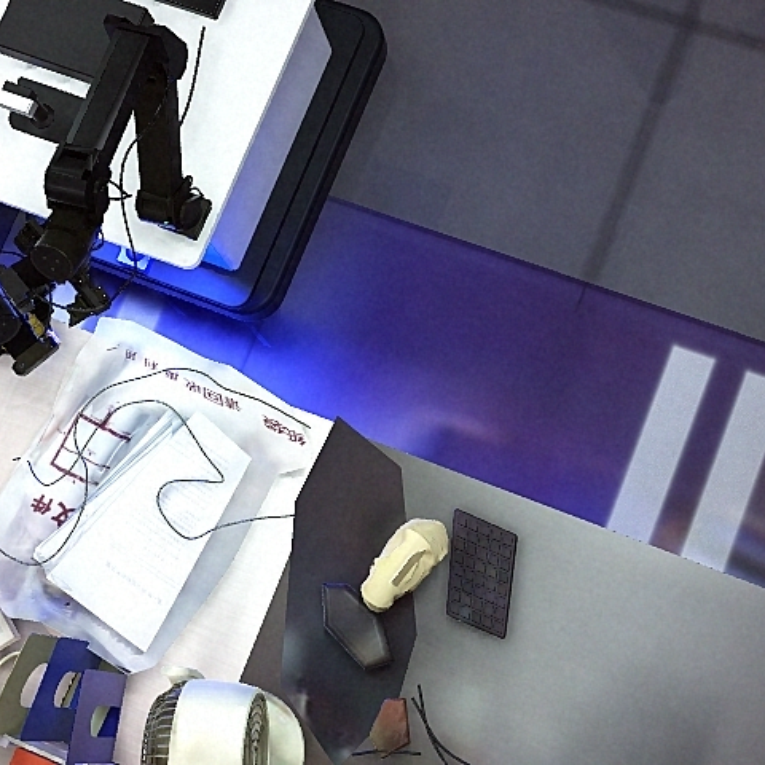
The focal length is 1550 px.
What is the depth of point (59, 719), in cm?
222.3
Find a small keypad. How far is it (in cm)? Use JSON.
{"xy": [482, 558], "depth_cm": 226.1}
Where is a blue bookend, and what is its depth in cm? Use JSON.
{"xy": [90, 698], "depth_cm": 215.8}
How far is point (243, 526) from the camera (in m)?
2.312
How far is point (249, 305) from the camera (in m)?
3.075
